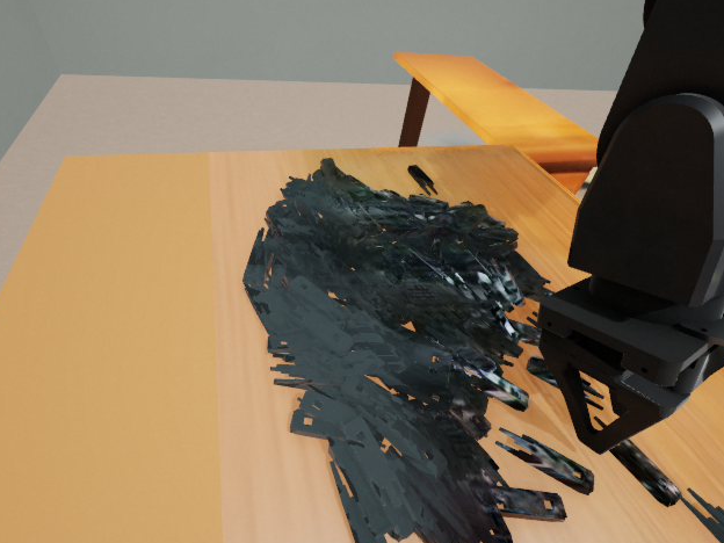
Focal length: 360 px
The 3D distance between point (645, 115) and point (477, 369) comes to 171 millimetres.
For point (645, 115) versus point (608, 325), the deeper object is point (608, 325).
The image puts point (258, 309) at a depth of 270 millimetres.
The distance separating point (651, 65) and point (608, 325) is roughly 113 millimetres.
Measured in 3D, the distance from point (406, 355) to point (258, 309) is 116 millimetres.
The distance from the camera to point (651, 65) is 146 millimetres.
